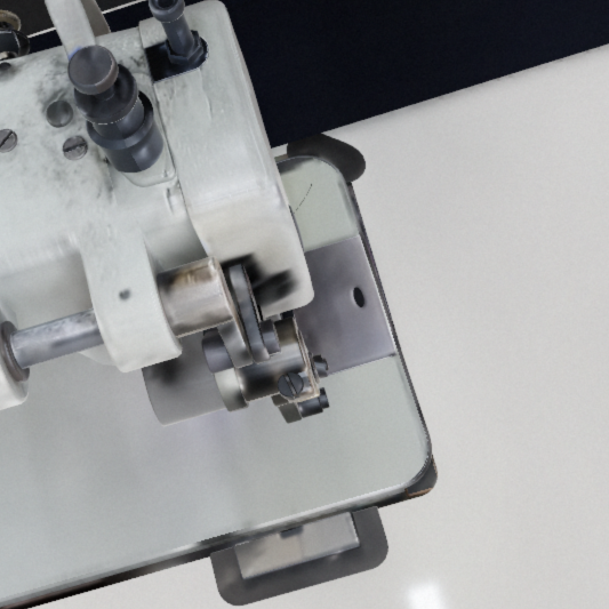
distance camera to the surface at column 152, row 261: 14.6 in
viewer distance to the white sewing machine at column 107, row 361: 18.2 in
Distance (the surface at column 152, row 261, the white sewing machine at column 107, row 361): 4.0 in
extra camera distance the surface at column 351, row 499 compared to the surface at column 131, row 98: 8.2 in
greater camera distance (the surface at column 275, row 6, the surface at column 86, row 63): the surface at column 275, row 6
the surface at column 27, row 519 distance from lens: 22.2 in
the surface at column 489, row 1 camera distance: 24.6 in
